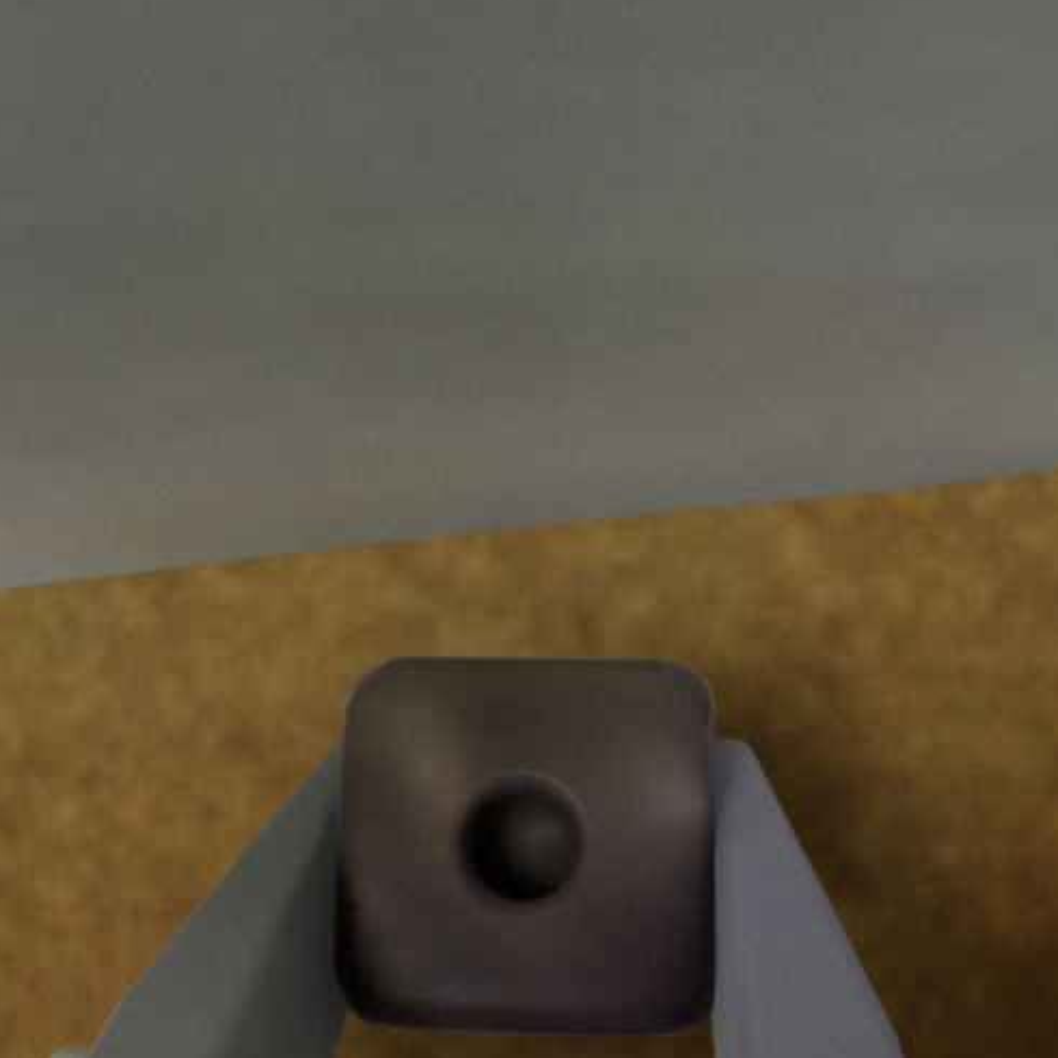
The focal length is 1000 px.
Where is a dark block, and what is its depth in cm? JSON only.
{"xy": [581, 784], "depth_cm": 8.8}
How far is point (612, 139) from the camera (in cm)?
8.5
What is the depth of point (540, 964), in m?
0.08
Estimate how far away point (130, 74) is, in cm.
6.5
